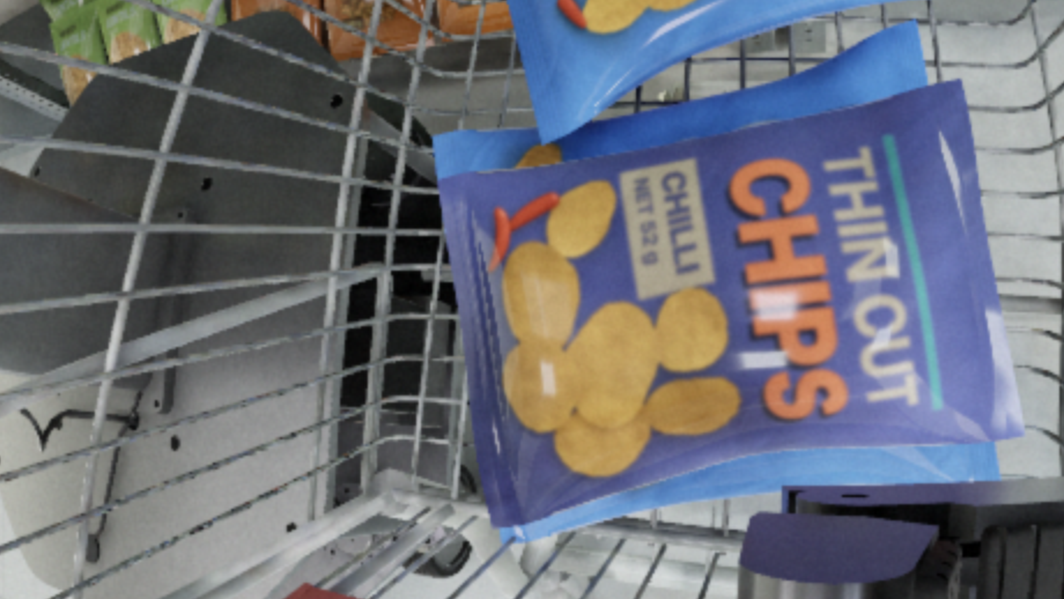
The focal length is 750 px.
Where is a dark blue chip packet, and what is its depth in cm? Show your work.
Location: (634, 304)
Edges: (696, 138), (753, 455)
Size in pixels = √((753 - 696)² + (455 - 138)²) = 322 px
True size ≈ 11.1 cm
Distance from the camera = focal length × true size / size in pixels = 750 × 11.1 / 322 = 25.9 cm
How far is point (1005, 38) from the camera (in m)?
0.79
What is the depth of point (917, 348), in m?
0.23
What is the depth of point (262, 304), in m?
0.32
